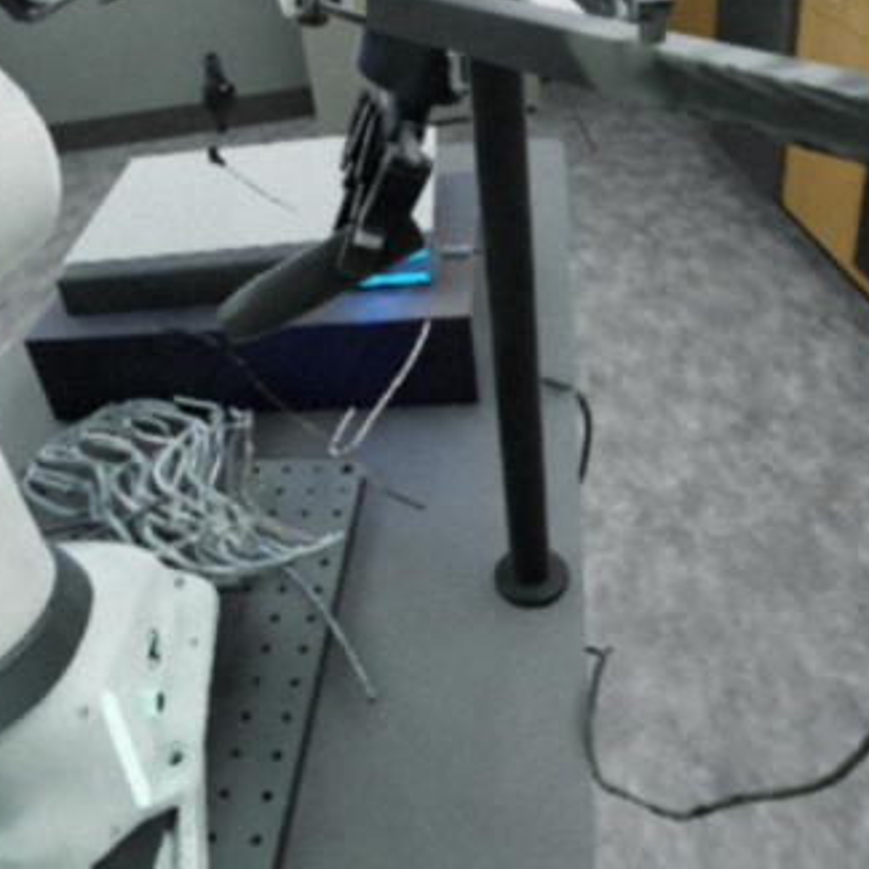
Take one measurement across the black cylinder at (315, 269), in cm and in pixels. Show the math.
Actual size ~ 3.9 cm
Edges: (304, 248), (332, 299)
Apparent size = sqrt((332 - 304)**2 + (299 - 248)**2) = 58 px
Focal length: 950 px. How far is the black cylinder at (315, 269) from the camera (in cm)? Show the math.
Depth = focal length * actual size / apparent size = 950 * 3.9 / 58 = 63.9 cm
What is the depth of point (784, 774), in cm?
152.4
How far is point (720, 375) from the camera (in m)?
2.441
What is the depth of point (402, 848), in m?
0.514
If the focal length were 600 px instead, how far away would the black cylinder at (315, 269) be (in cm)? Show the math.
Depth = focal length * actual size / apparent size = 600 * 3.9 / 58 = 40.3 cm
